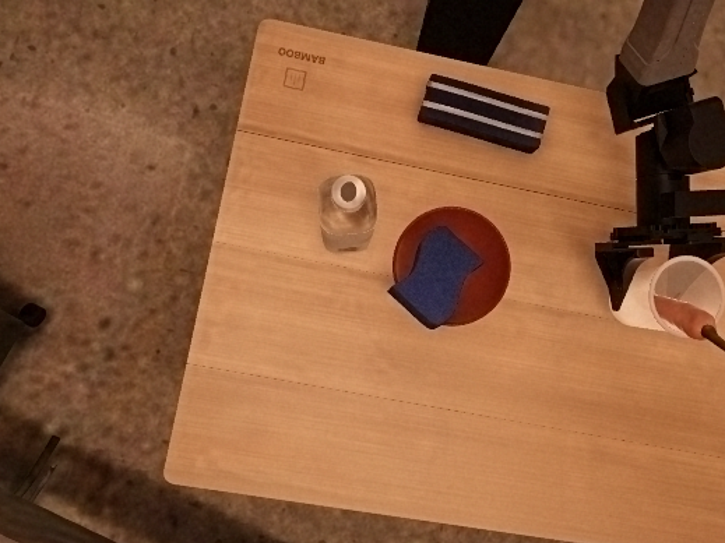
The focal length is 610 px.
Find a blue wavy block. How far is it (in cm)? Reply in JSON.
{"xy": [435, 263], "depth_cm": 72.6}
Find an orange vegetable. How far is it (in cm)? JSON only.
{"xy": [679, 316], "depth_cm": 66.1}
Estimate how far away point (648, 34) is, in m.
0.612
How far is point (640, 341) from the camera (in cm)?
81.7
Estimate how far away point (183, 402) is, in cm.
75.1
